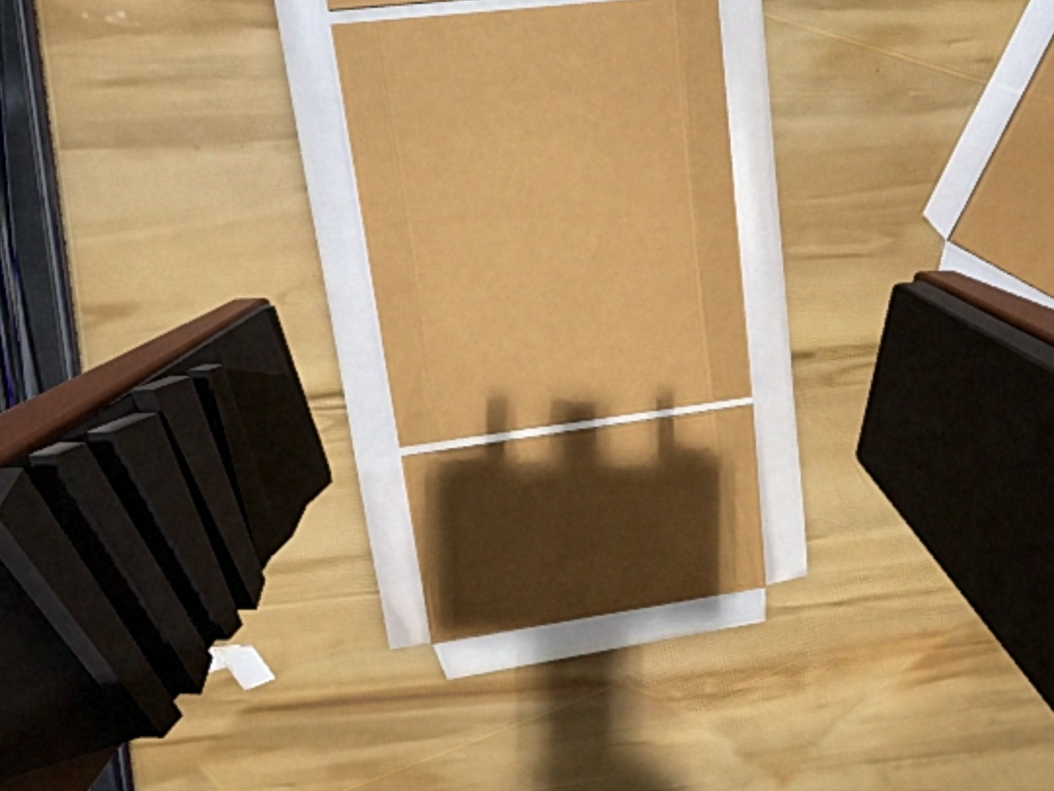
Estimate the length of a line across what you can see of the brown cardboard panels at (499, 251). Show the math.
True size ~ 23.9 cm
Opposite edges: (325, 281), (777, 205)
Size in the image = sqrt((777 - 325)**2 + (281 - 205)**2) = 458 px
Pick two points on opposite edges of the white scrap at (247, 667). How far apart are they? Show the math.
True size ~ 2.7 cm
Opposite edges: (231, 645), (259, 683)
Size in the image = sqrt((259 - 231)**2 + (683 - 645)**2) = 47 px
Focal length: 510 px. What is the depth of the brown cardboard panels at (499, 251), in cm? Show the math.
Depth = focal length * true size / size in the image = 510 * 23.9 / 458 = 26.6 cm
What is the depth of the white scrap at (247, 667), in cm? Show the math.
Depth = focal length * true size / size in the image = 510 * 2.7 / 47 = 29.3 cm
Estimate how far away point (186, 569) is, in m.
0.045
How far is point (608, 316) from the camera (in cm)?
27.0
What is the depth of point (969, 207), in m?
0.281
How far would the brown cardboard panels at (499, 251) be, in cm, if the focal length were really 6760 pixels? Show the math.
Depth = focal length * true size / size in the image = 6760 * 23.9 / 458 = 352.8 cm
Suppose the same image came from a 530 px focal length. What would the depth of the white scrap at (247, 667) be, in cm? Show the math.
Depth = focal length * true size / size in the image = 530 * 2.7 / 47 = 30.4 cm
